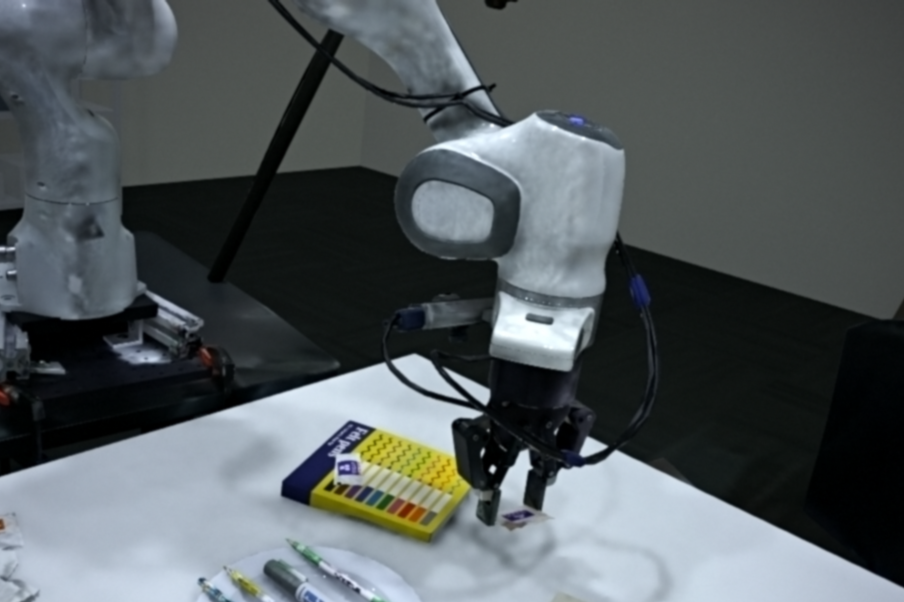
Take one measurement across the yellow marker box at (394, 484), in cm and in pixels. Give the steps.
Real size ≈ 16.8 cm
Edge pixels: (309, 456), (458, 506)
Apparent size = √((458 − 309)² + (506 − 456)²) = 157 px
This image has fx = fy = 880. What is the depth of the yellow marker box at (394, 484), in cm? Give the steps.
Depth = focal length × real size / apparent size = 880 × 16.8 / 157 = 94.2 cm
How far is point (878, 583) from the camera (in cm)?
85.7
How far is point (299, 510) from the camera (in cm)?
87.5
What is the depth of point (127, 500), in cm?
86.1
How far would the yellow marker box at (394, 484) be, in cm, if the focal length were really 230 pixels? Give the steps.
Depth = focal length × real size / apparent size = 230 × 16.8 / 157 = 24.6 cm
